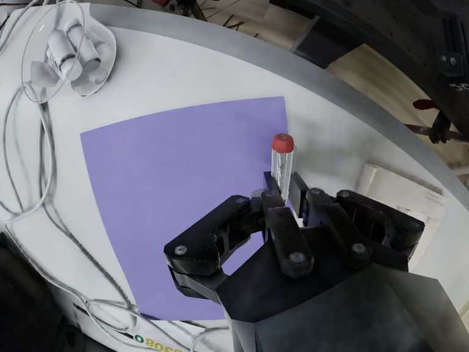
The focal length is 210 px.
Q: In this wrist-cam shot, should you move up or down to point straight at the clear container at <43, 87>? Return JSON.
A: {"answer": "up"}
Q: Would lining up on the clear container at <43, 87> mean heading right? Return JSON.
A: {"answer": false}
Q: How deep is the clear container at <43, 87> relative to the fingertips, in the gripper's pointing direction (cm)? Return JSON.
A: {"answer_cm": 3.6}
